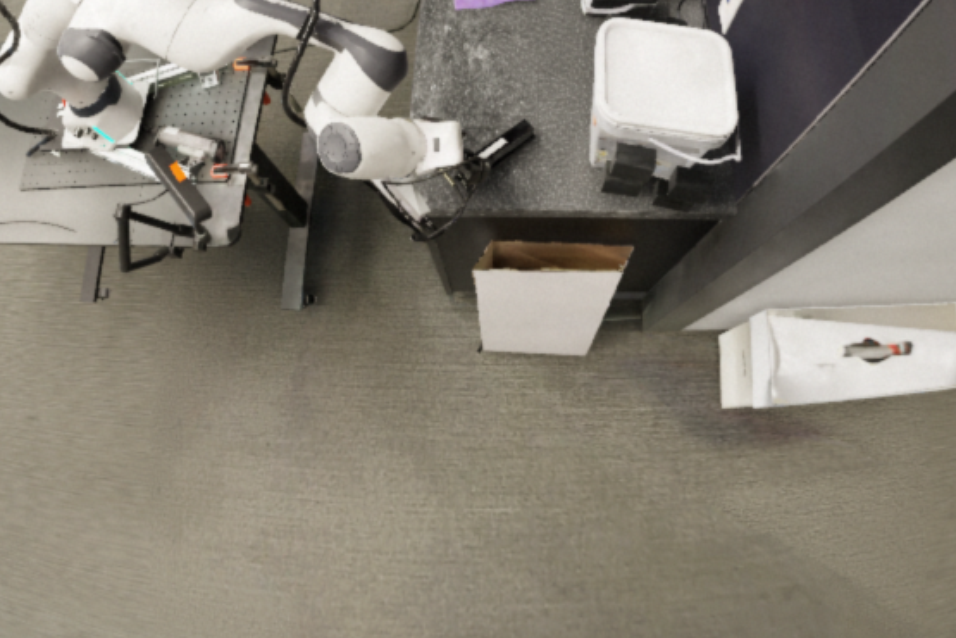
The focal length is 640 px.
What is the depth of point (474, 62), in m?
1.21
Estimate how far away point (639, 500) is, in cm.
183.2
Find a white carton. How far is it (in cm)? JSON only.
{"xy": [848, 357], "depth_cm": 153.0}
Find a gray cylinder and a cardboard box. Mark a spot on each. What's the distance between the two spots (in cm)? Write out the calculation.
Gray cylinder: at (204, 143), depth ≈ 120.4 cm
Cardboard box: at (509, 276), depth ≈ 135.5 cm
Gap across the image ≈ 69.5 cm
Depth gap = 135.5 − 120.4 = 15.1 cm
Straight-line distance = √(gap across the image² + depth gap²) = √(69.5² + 15.1²) = 71.1 cm
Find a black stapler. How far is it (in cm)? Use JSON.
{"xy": [515, 140], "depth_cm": 111.9}
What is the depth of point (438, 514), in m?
1.80
